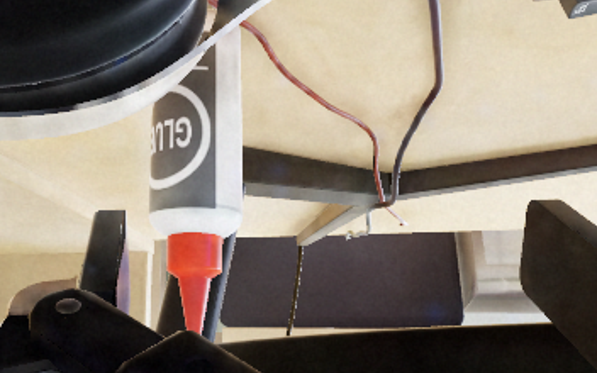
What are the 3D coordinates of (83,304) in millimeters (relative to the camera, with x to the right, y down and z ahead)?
(-33, 18, 110)

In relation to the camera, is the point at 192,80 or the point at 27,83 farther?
the point at 192,80

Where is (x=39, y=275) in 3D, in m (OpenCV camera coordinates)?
(-0.342, 0.119, 0.931)

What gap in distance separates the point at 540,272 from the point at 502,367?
0.461 metres

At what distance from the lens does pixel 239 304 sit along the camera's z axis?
75.44 inches

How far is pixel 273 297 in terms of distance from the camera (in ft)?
6.262

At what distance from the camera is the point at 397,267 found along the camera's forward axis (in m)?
1.887

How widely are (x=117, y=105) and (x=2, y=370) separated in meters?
0.085

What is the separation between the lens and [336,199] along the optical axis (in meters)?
0.622

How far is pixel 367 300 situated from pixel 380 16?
5.170 ft

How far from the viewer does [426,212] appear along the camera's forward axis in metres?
0.794

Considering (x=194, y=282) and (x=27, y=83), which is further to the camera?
(x=194, y=282)

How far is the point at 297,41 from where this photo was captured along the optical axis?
370mm

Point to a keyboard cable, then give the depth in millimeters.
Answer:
(438, 43), 367 millimeters

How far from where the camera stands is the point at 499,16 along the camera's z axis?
0.355 m

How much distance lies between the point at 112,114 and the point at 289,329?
688 mm

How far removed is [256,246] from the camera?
1.945 meters
